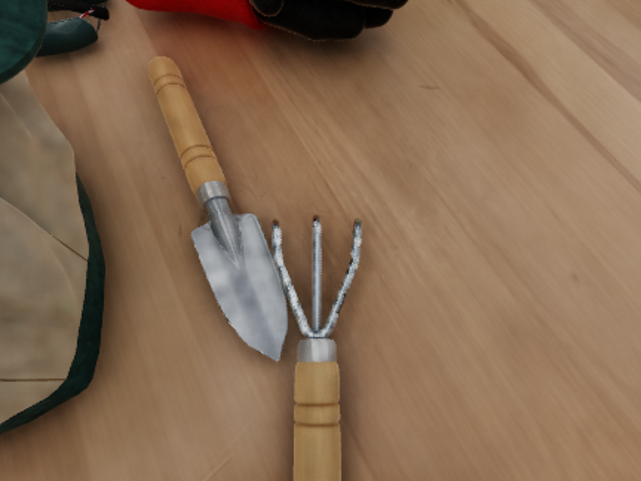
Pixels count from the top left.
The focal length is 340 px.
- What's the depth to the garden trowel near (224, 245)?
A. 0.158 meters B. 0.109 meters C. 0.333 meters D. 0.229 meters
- A
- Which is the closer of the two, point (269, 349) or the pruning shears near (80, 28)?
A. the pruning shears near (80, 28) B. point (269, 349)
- B
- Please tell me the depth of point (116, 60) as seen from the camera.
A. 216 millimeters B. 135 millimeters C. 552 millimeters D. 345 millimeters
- A
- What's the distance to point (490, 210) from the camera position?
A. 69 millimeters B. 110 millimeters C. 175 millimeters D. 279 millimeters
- C
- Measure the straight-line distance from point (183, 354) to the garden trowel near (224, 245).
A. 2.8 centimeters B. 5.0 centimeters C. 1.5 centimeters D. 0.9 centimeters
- B
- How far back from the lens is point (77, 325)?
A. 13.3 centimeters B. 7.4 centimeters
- A
